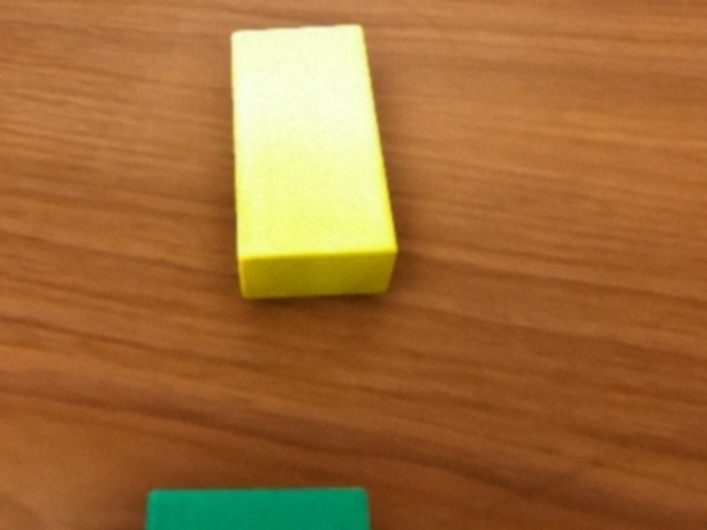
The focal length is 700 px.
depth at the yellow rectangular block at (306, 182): 133mm.
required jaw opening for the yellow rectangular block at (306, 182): 28mm.
